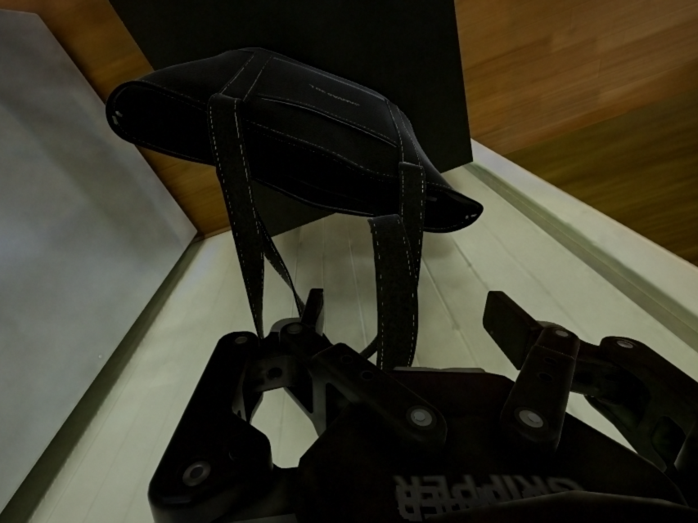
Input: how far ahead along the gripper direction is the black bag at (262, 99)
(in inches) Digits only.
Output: 10.4
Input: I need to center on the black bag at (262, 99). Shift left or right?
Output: left
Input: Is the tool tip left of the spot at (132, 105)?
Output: No
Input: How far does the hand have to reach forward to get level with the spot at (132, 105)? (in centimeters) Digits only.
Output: 22.2
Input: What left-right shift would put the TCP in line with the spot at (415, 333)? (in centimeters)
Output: right by 2.2
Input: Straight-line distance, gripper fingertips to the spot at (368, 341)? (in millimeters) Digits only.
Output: 410
